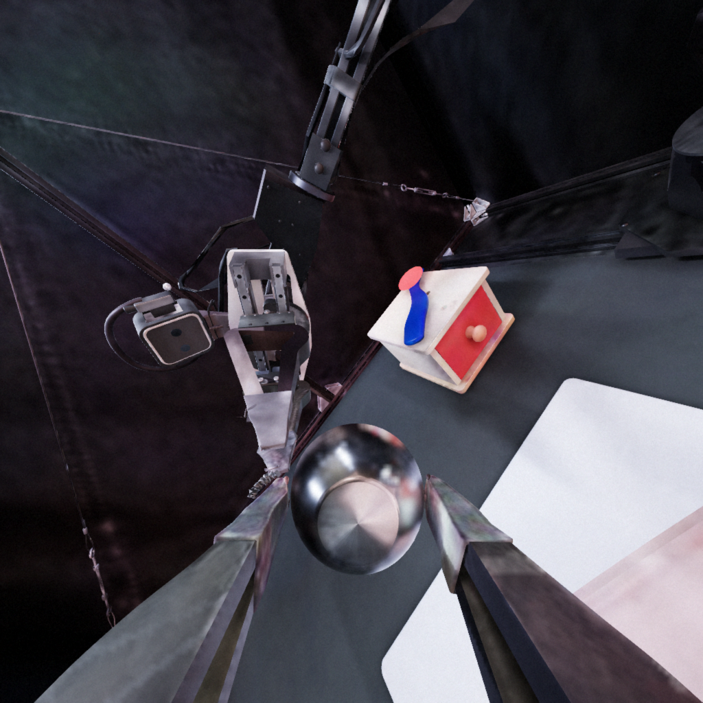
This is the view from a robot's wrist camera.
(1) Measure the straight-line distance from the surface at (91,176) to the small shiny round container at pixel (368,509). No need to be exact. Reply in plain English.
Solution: Going straight from the surface at (91,176) to the small shiny round container at pixel (368,509) covers 54 cm.
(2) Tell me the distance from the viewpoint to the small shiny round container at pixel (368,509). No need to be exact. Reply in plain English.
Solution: In camera coordinates, the small shiny round container at pixel (368,509) has a depth of 8 cm.
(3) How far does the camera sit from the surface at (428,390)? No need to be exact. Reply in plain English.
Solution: The surface at (428,390) is at a depth of 43 cm.
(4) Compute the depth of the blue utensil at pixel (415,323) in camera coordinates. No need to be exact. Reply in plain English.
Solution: The picture puts the blue utensil at pixel (415,323) at a depth of 35 cm.
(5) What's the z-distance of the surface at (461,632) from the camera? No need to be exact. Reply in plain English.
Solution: The picture puts the surface at (461,632) at a depth of 22 cm.
